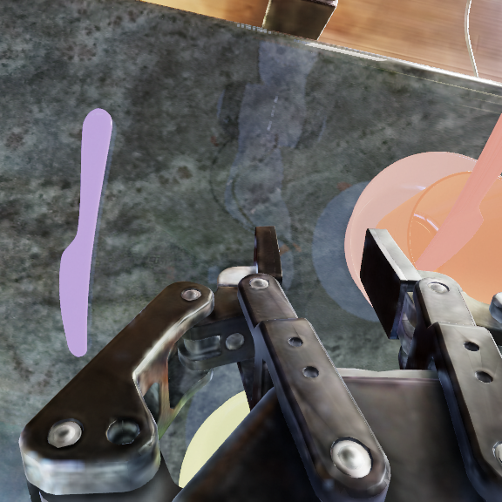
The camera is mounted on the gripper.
the red knife at x=452, y=231 left-right offset relative to the gripper: Right 10 centimetres
gap fingertips the purple knife at x=95, y=142: 21 centimetres
